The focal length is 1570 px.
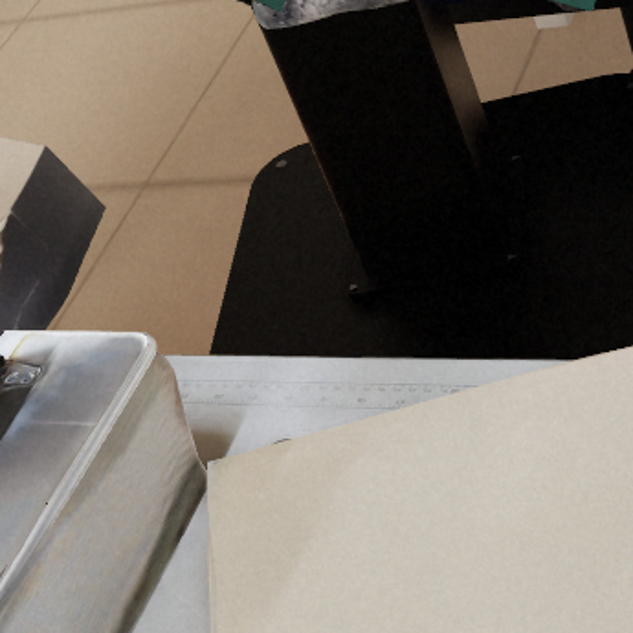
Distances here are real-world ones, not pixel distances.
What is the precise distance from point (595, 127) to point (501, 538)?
3.015 ft

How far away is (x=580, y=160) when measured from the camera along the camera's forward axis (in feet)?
5.234

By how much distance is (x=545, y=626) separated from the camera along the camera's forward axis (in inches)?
29.01

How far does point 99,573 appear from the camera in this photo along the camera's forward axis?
0.835 meters

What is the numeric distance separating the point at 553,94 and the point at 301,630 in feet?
3.383

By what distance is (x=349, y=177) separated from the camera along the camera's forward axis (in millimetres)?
1466

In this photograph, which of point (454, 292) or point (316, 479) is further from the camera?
point (454, 292)

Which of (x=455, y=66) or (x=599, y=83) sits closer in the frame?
(x=455, y=66)

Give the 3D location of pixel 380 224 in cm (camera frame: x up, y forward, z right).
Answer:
(8.8, 150.0, 6.1)

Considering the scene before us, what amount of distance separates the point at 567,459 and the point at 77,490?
0.834 feet

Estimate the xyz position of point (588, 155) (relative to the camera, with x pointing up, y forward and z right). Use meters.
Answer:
(0.164, 1.598, 0.276)

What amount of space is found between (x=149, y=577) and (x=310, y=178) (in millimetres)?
922

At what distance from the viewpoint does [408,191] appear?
4.820ft

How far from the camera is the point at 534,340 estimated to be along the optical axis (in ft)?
4.657

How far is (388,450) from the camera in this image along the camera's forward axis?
859 mm

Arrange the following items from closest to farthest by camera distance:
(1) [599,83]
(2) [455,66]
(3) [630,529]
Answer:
(3) [630,529] < (2) [455,66] < (1) [599,83]

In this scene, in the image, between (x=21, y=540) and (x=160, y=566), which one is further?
(x=160, y=566)

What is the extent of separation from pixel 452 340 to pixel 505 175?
22.4cm

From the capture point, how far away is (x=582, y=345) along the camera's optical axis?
4.570 feet

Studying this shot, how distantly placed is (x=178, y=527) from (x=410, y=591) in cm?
17.0

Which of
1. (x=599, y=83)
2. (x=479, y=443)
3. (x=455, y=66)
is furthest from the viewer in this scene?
(x=599, y=83)

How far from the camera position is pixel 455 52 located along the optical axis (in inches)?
57.92

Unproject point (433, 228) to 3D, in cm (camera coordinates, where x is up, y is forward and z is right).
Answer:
(8.4, 149.5, 11.2)
